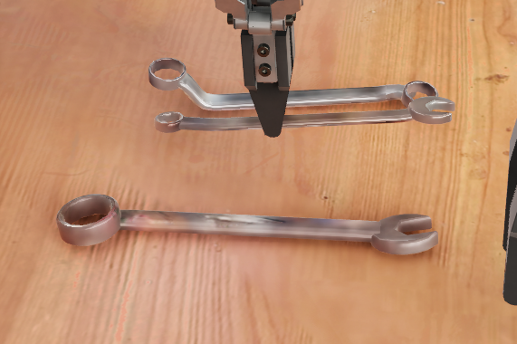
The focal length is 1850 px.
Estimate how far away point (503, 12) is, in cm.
99.7
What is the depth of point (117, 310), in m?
0.782
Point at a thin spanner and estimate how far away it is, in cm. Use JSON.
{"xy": [423, 110], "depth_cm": 84.3}
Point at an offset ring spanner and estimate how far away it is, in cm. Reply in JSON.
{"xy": [405, 94], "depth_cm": 90.1}
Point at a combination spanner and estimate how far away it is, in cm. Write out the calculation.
Location: (392, 230)
Endpoints: (56, 219), (426, 229)
Apparent size = sqrt((426 - 56)**2 + (229 - 219)**2) = 370 px
Real size ~ 16.6 cm
Distance from the camera = focal length * real size / apparent size = 1850 * 16.6 / 370 = 83.0 cm
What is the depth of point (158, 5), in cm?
100.5
